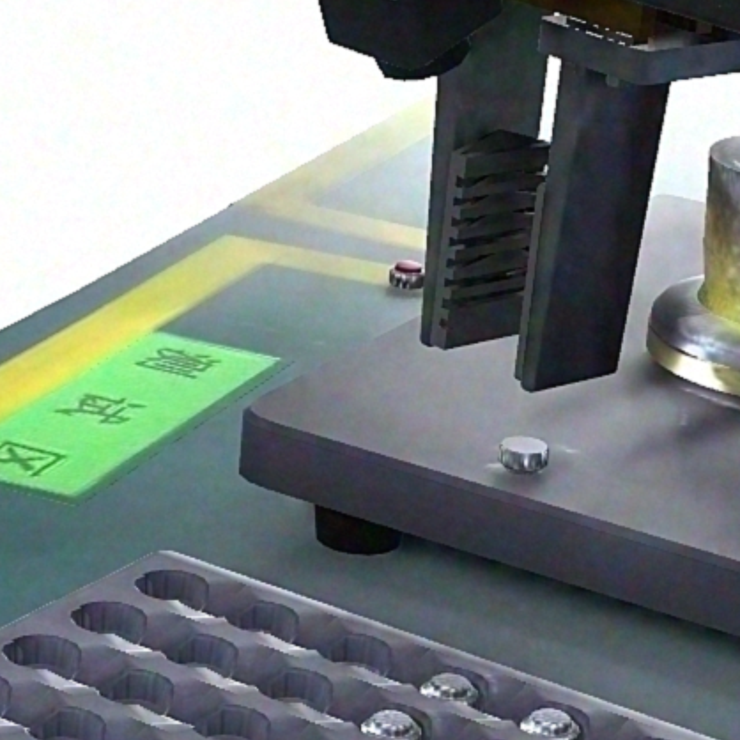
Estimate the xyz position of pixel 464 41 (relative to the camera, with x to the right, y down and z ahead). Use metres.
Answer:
(0.017, -0.057, 0.500)

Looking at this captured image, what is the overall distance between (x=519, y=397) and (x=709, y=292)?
0.170ft

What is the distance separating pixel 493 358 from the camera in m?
0.618

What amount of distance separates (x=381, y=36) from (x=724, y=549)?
117 mm

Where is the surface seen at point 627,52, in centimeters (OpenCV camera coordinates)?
(4.4, -5.4, 49.0)

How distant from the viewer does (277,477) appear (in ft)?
1.878

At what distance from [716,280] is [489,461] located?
81 millimetres

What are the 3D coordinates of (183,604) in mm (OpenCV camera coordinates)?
(-33, 41, 503)

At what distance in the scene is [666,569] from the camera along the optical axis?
531mm

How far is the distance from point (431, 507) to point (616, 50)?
10.7 cm

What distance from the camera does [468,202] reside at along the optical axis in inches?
21.24

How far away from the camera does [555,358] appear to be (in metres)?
0.531

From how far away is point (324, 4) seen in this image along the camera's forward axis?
1.628 feet

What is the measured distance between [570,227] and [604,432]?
0.073 metres

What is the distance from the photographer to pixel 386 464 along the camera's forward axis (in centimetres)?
55.8

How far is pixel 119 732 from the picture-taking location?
1.500 feet

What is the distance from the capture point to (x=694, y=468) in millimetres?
566
